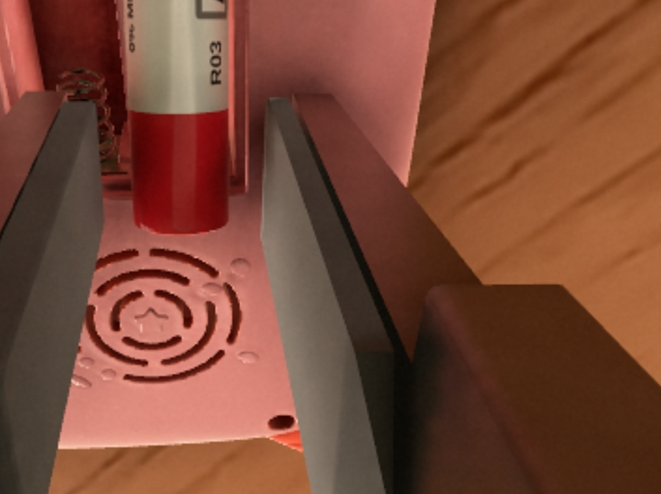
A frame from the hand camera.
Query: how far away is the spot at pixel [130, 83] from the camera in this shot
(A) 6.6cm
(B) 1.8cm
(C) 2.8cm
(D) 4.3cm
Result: A
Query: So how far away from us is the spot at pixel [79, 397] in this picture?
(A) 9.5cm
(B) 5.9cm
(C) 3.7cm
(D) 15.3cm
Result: A
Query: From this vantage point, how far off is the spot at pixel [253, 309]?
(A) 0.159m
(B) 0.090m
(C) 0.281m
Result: B
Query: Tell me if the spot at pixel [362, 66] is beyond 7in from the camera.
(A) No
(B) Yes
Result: A
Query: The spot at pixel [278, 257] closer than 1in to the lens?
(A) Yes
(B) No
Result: B
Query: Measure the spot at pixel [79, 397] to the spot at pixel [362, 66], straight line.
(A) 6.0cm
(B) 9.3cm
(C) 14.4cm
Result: A
